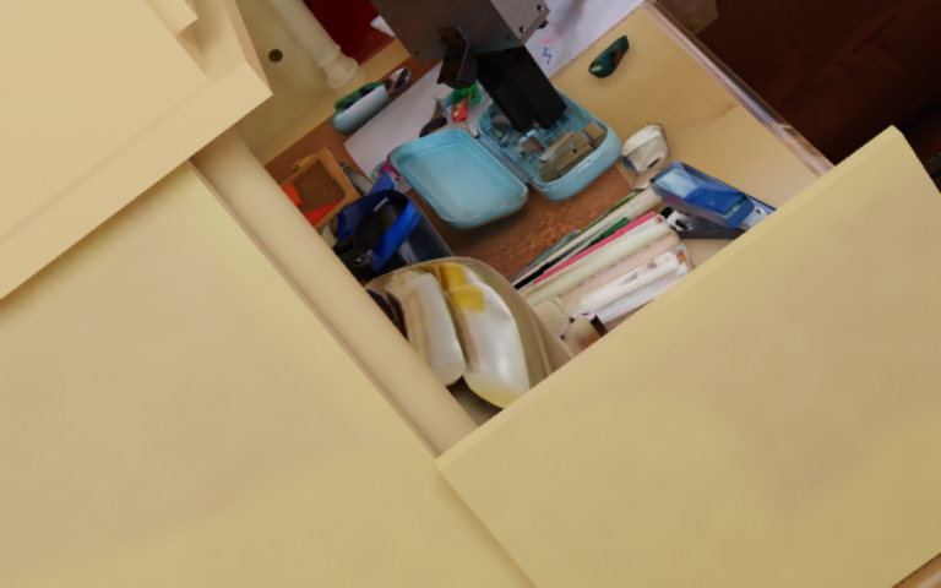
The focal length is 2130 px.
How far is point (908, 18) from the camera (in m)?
3.241
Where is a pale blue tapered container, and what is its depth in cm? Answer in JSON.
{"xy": [363, 97], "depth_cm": 210.4}
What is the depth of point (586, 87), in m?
1.869
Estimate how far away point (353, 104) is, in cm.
210.5
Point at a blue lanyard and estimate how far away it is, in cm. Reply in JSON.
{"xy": [371, 260], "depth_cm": 169.1}
